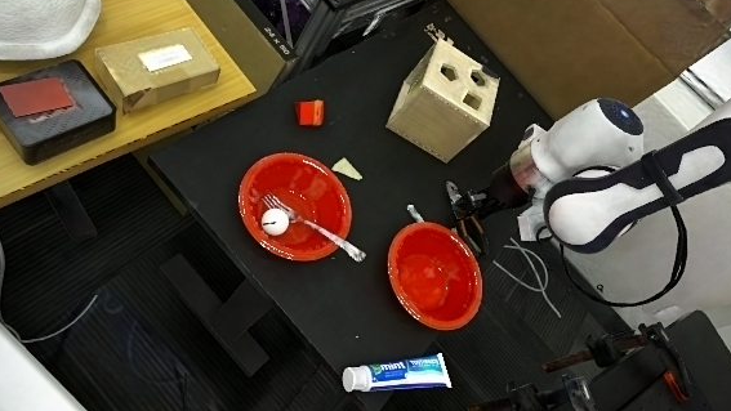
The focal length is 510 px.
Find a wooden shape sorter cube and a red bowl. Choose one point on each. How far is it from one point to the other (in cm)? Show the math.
Wooden shape sorter cube: pixel (460, 108), depth ≈ 89.7 cm
Red bowl: pixel (431, 282), depth ≈ 86.2 cm
Offset in the image plane ≈ 30.2 cm
Depth offset = 89.7 − 86.2 = 3.5 cm
Distance = √(offset in the image plane² + depth offset²) = √(30.2² + 3.5²) = 30.4 cm
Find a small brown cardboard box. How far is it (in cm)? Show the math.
Location: (173, 56)
Edge pixels: (104, 84), (208, 49)
Apparent span = √((208 − 104)² + (84 − 49)²) = 110 px
Actual span ≈ 15.9 cm
Depth = focal length × actual span ÷ apparent span = 510 × 15.9 ÷ 110 = 73.7 cm
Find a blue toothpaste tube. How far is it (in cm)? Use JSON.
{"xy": [427, 375], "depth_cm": 75.4}
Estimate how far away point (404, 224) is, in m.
0.90
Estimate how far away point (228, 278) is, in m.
1.47
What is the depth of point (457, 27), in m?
1.25
